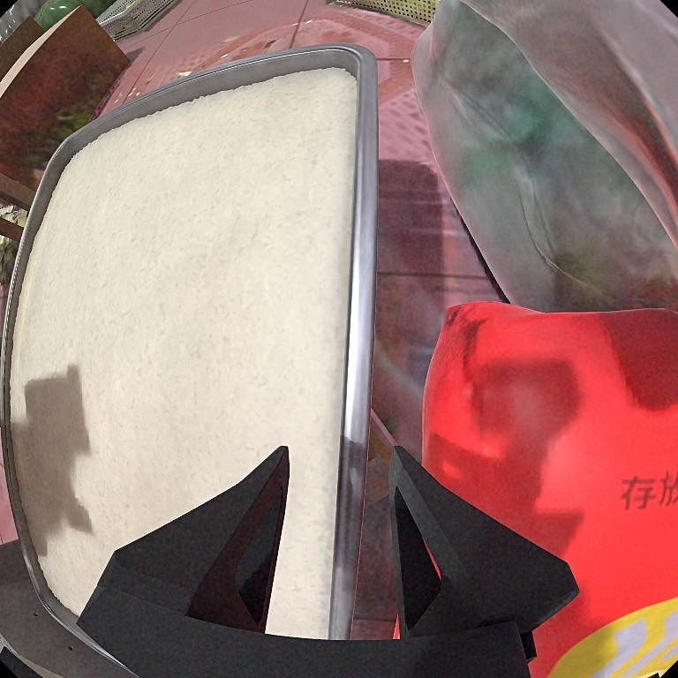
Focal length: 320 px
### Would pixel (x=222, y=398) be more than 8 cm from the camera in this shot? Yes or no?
Yes

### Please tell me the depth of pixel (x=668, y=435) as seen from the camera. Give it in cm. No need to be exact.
8 cm

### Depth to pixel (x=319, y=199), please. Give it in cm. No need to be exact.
18 cm

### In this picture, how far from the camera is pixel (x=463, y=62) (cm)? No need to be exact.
18 cm

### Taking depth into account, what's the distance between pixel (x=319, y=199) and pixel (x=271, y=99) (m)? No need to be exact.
0.11 m

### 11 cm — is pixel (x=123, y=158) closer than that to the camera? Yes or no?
No

